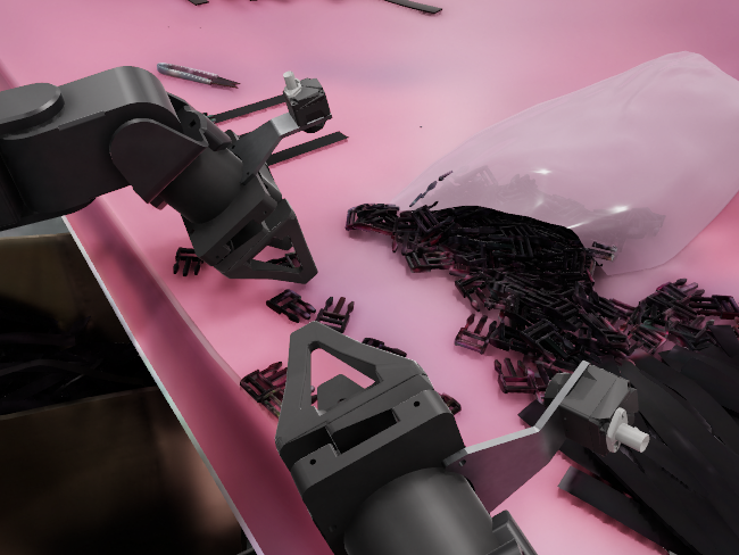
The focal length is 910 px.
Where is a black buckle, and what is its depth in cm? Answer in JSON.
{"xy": [551, 265], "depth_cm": 68.2}
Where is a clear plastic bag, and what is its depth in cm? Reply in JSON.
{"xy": [665, 135], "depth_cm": 81.5}
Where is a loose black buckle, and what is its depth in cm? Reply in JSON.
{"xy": [343, 317], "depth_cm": 65.9}
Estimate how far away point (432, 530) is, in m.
0.333
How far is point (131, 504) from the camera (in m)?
0.828
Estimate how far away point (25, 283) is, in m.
0.941
